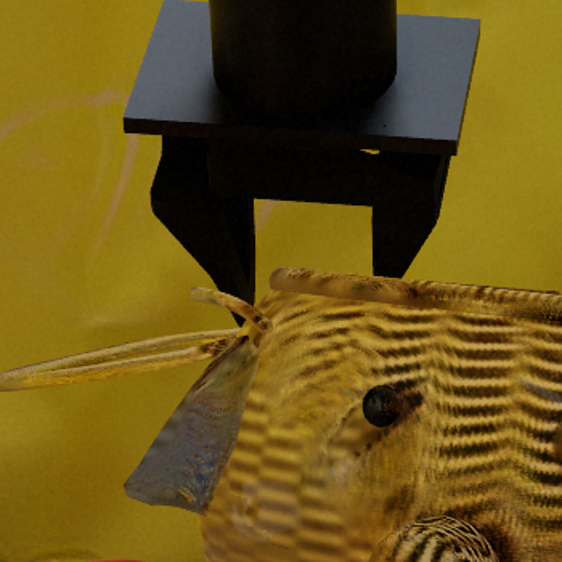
**Can you tell how far the surface at <415, 97> is from the camera (cm)? Tell me briefly.**
It's 85.5 cm away.

**camera to the surface at <223, 402> distance pls
Use cm. Tell me briefly.**
Maybe 86.5 cm.

**Depth to the surface at <312, 297>, please. Use cm. Tell me briefly.**
It's roughly 85.8 cm from the lens.

**i need the depth for the surface at <548, 394>
Use cm. Tell me briefly.**
I'd say 79.8 cm.

**Where along the depth axis is the surface at <370, 137>, counting from the camera (cm)? Tell me briefly.**
Close to 84.2 cm.

**what depth is the surface at <357, 37> at
Use cm. Tell me briefly.**
The camera is 83.4 cm from the surface at <357, 37>.

**Is distance camera to the surface at <386, 65> smaller than 40 cm? Write 1 for yes and 0 for no.**
0

